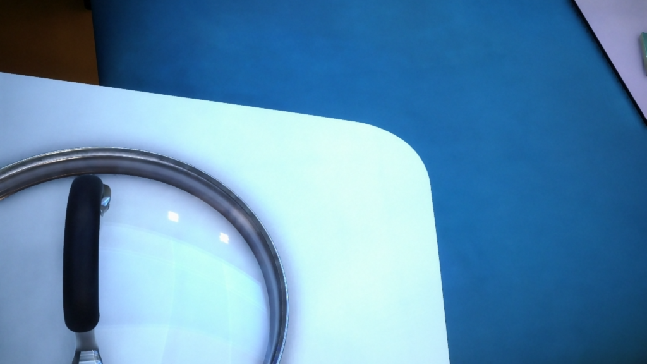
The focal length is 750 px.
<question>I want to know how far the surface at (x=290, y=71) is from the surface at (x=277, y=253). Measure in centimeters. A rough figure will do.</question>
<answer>36 cm.</answer>
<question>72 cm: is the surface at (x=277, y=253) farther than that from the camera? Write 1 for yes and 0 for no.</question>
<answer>0</answer>
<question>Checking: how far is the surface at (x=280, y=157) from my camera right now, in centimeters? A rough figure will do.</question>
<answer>40 cm.</answer>
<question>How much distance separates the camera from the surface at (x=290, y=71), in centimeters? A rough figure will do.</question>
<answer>68 cm.</answer>
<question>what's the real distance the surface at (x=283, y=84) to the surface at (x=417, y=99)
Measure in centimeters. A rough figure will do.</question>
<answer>12 cm.</answer>
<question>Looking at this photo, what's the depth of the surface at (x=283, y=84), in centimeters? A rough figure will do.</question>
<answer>67 cm.</answer>
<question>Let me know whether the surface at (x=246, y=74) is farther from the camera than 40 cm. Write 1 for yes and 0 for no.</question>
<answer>1</answer>
